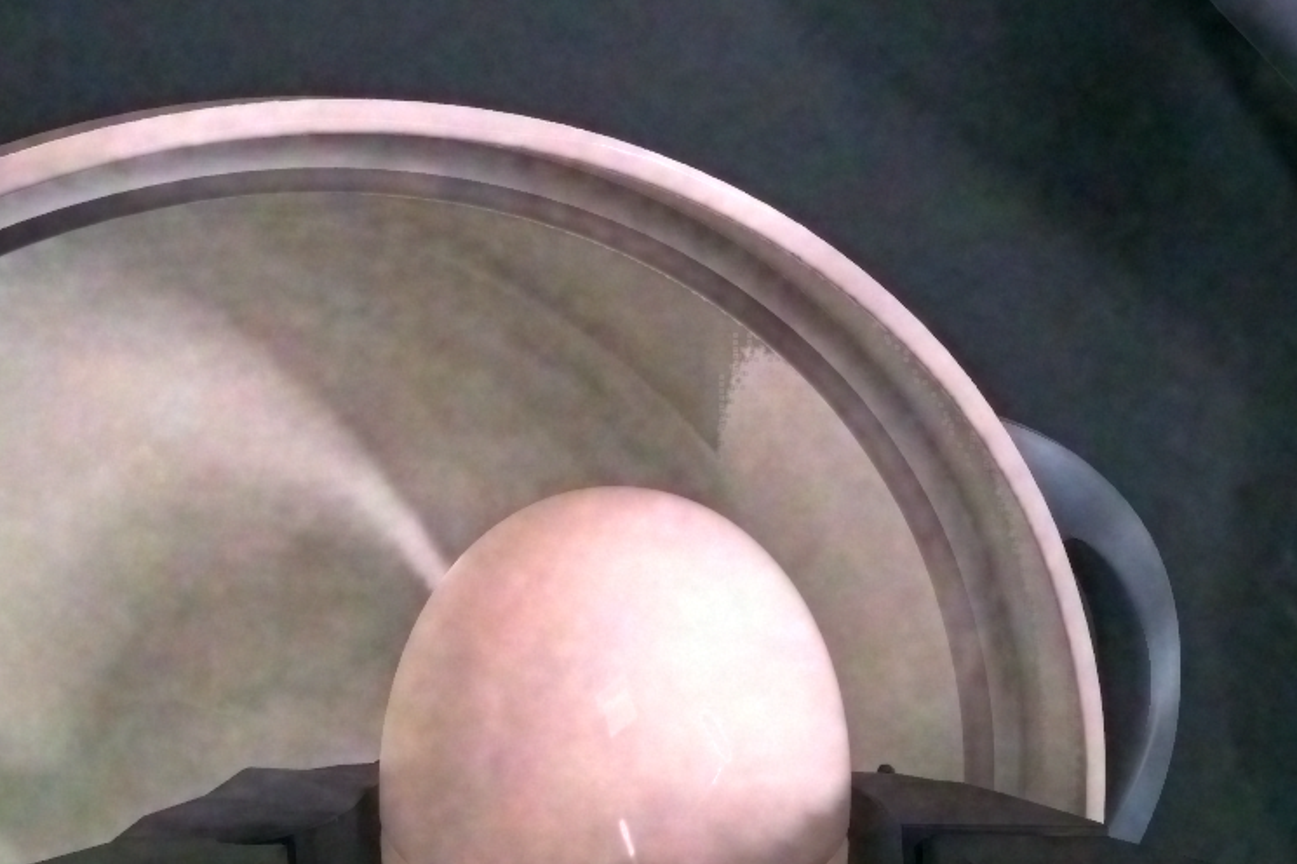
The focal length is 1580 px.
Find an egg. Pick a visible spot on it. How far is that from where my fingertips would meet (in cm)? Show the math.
Where the fingertips would meet: at (614, 789), depth ≈ 13.5 cm
Egg: at (523, 734), depth ≈ 10.7 cm
Ahead = object depth - fingertip depth = 10.7 - 13.5 = -2.8 cm
Right of the fingertips ≈ -0.6 cm
Down from the fingertips ≈ -0.7 cm
Total distance = √(ahead² + right² + down²) = √((-2.8)² + (-0.6)² + (-0.7)²) = 2.9 cm
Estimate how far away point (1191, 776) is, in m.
0.213
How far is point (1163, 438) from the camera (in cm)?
19.4
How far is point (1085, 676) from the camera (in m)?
0.120
